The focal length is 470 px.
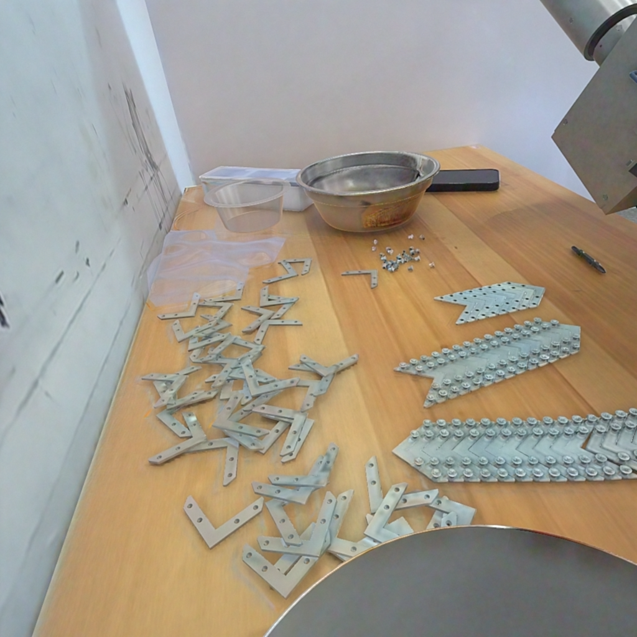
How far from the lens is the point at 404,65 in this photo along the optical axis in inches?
34.20

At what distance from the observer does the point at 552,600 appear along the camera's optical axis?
158mm

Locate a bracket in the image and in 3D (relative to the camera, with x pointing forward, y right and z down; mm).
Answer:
[479, 374], at (380, 129, 45)

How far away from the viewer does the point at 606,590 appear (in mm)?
143

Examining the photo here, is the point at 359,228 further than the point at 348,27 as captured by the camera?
No

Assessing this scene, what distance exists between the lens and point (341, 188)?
0.739 meters

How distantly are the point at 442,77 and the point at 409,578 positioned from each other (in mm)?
930

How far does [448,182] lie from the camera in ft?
2.437

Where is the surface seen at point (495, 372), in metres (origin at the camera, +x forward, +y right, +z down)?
(0.380, 0.142, 0.043)

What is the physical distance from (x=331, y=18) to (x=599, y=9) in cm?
60.1

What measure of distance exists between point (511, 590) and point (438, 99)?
92.0cm

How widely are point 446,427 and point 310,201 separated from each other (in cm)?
51.1

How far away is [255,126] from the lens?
89.1 cm

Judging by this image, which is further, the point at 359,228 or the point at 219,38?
the point at 219,38

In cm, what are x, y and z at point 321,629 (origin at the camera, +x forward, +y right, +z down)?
(14.9, 0.1, 9.8)

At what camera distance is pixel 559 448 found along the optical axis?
0.312m

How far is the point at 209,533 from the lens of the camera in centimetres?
28.7

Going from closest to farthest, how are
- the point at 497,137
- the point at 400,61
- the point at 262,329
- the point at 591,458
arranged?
the point at 591,458, the point at 262,329, the point at 400,61, the point at 497,137

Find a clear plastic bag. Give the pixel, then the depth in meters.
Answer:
(203, 262), 0.586 meters
